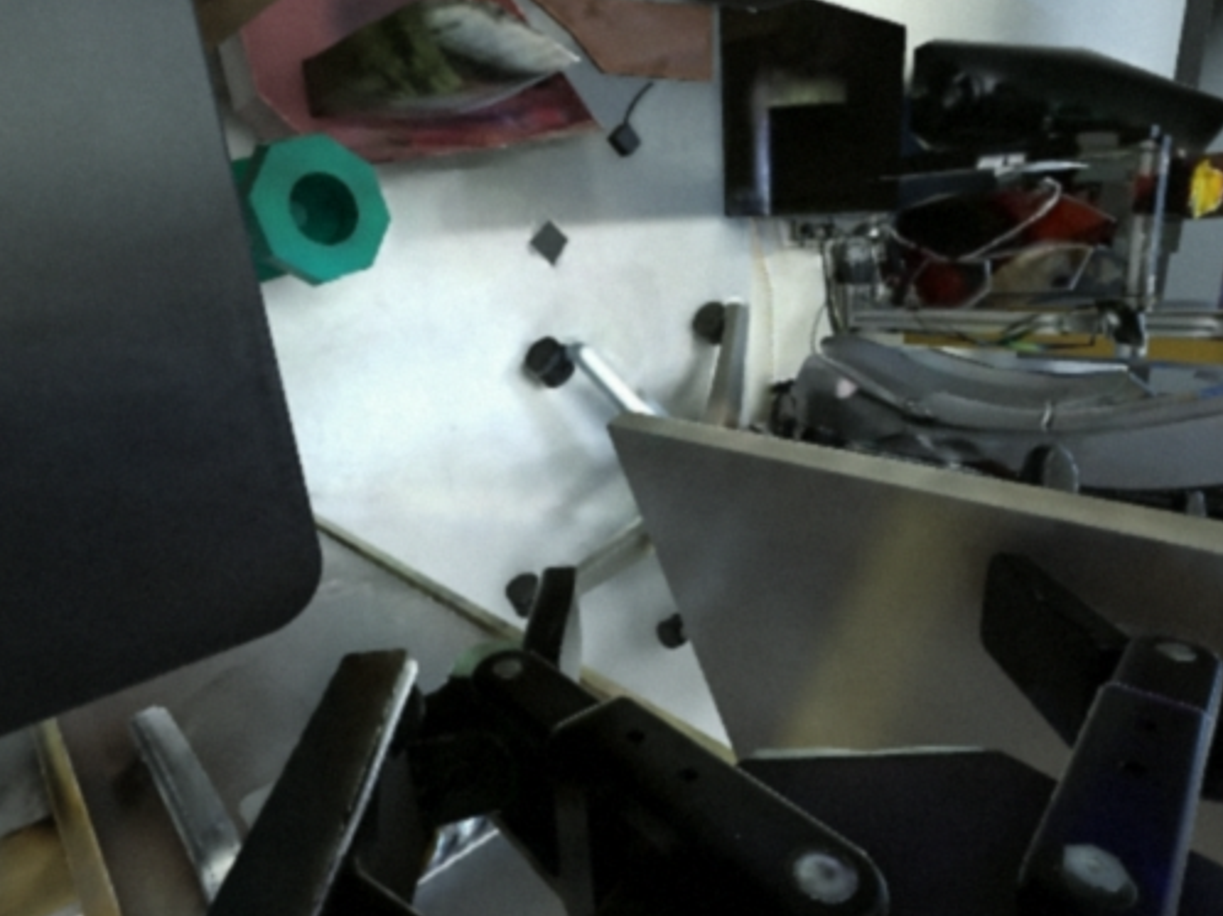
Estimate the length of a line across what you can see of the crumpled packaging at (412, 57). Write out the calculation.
Real span ≈ 29.6 cm
Edges: (310, 57), (579, 57)
Span in pixels = 579 - 310 = 269 px
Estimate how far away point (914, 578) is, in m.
0.18
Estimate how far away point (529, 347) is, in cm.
112.4
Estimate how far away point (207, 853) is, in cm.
32.9
